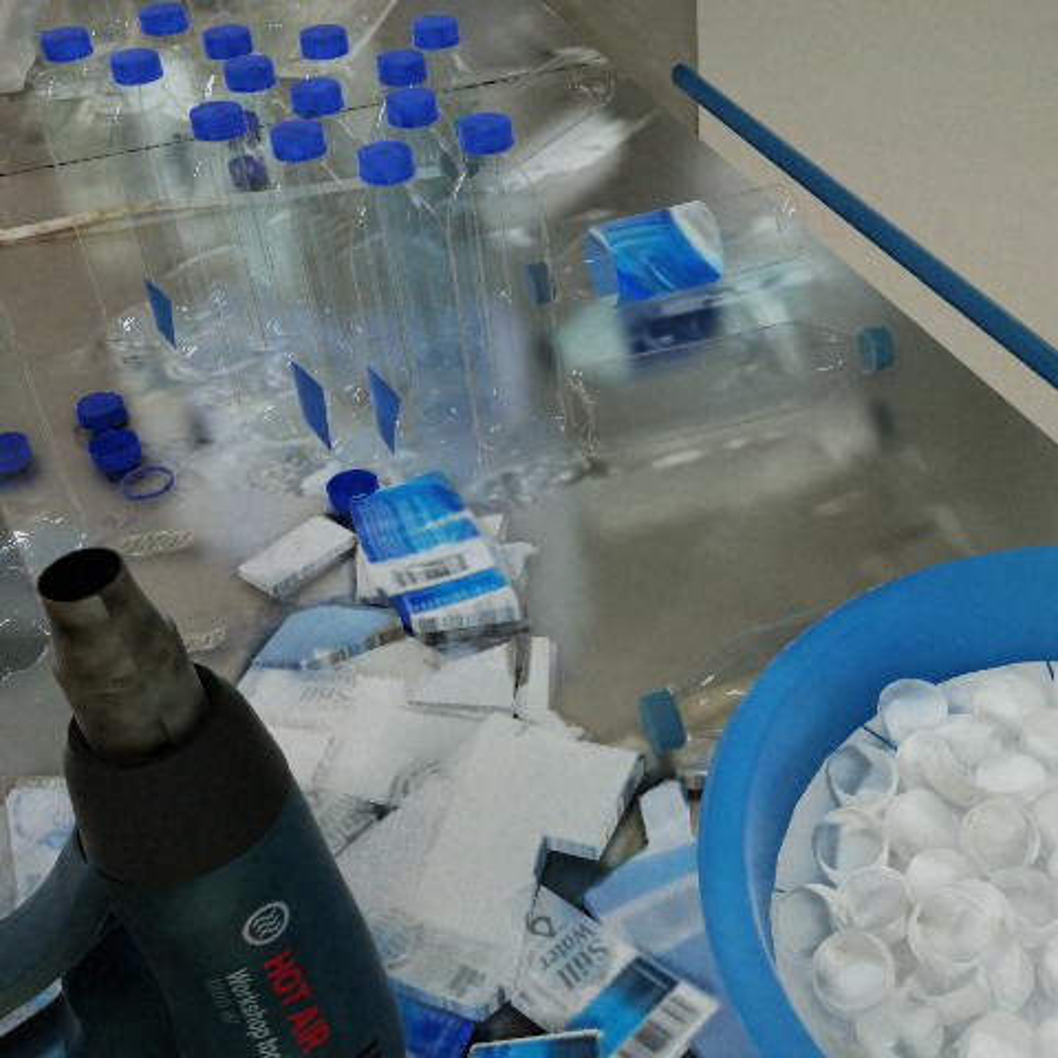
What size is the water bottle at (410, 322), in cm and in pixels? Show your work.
True size ≈ 19.7 cm
Endpoints: (385, 141), (434, 484)
Size in pixels = √((434 − 385)² + (484 − 141)²) = 346 px
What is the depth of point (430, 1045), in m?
0.55
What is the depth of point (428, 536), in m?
0.79
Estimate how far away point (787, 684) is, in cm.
57.3
